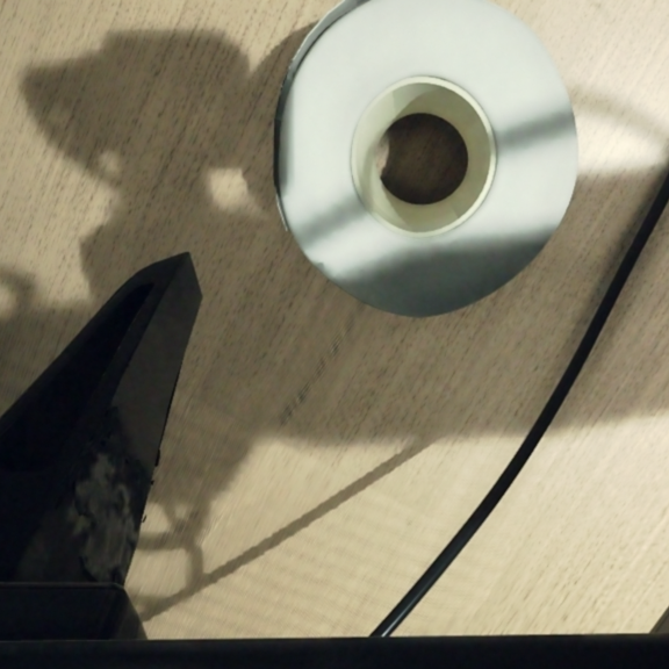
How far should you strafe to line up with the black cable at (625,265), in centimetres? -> right 7.3 cm
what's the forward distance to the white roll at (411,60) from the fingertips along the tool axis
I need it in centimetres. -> 6.5 cm
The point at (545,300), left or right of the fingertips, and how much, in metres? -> right 0.045 m
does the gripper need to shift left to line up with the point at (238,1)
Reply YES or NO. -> YES
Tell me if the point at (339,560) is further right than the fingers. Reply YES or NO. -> NO
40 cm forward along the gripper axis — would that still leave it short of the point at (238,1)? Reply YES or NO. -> NO
